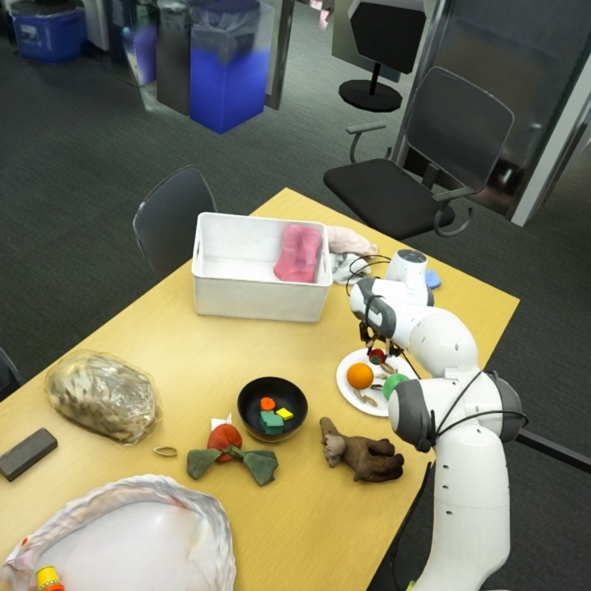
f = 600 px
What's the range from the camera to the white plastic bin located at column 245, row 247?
1.87 meters

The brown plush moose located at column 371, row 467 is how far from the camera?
1.38 meters

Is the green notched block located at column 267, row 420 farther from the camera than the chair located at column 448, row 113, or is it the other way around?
the chair

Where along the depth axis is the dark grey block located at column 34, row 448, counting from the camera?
1.32 meters

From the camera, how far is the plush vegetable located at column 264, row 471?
1.36 meters

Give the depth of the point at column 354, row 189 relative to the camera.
2.88 meters

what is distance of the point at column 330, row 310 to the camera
1.80 meters

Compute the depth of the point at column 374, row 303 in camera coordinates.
1.23 meters

